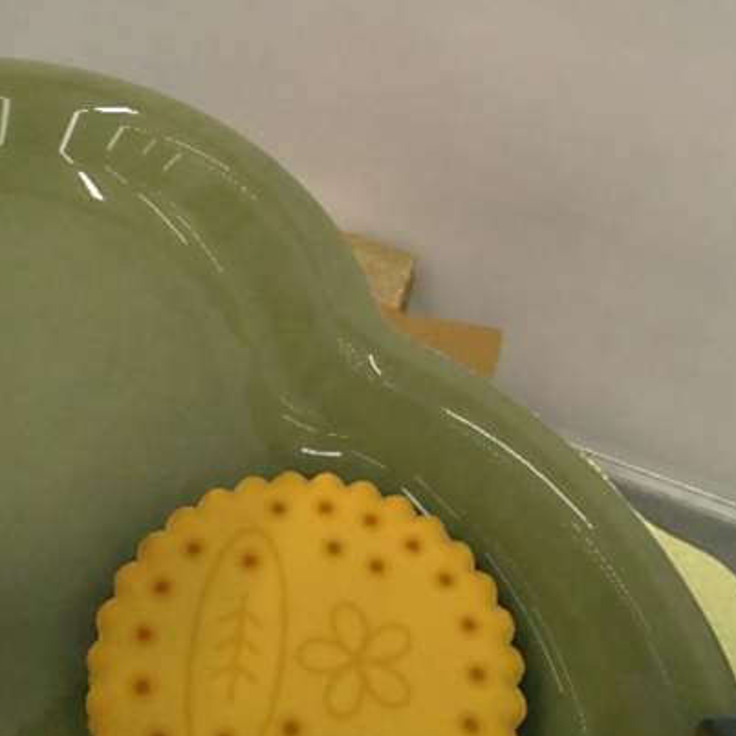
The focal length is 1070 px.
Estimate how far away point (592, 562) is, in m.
0.128
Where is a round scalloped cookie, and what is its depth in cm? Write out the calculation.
Pixel: (335, 705)
Endpoints: (87, 659), (521, 659)
Apparent size = 521 - 87 = 434 px
Real size ≈ 4.7 cm
Distance = focal length * real size / apparent size = 1070 * 4.7 / 434 = 11.6 cm
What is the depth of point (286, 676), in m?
0.115
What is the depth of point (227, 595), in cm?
12.0
